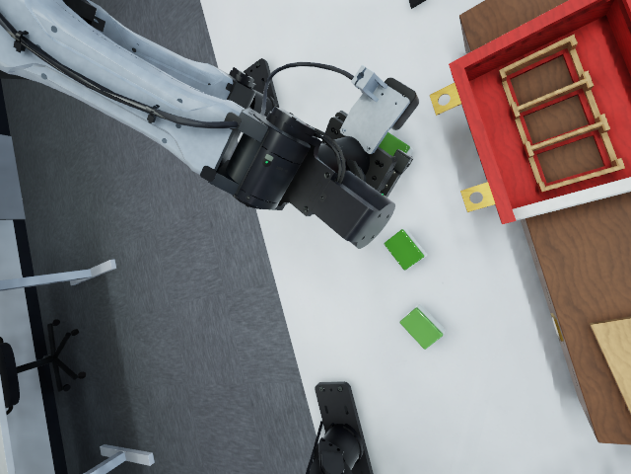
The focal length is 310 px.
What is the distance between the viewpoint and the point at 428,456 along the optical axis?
50.2cm

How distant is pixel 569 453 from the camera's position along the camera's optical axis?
0.417 metres

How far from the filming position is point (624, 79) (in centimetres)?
30.5

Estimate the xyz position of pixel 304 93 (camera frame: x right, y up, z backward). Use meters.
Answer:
(-0.022, 0.263, -0.576)

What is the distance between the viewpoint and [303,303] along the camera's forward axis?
60.0cm

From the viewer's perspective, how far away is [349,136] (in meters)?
0.389

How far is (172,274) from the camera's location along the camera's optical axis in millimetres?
1949

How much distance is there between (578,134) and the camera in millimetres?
315

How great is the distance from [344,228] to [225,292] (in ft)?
5.161

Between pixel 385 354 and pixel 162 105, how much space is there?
1.561 ft

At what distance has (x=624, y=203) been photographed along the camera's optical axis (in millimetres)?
312

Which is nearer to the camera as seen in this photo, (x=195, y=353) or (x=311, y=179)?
(x=311, y=179)

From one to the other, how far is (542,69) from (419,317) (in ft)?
1.087

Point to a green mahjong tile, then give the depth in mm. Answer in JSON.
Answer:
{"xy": [409, 253], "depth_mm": 473}

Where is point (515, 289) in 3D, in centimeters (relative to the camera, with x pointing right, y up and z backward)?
(26.7, -7.1, -43.5)

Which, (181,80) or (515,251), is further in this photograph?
(515,251)

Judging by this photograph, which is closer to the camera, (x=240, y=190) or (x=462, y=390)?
(x=240, y=190)

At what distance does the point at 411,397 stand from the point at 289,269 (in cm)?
30.0
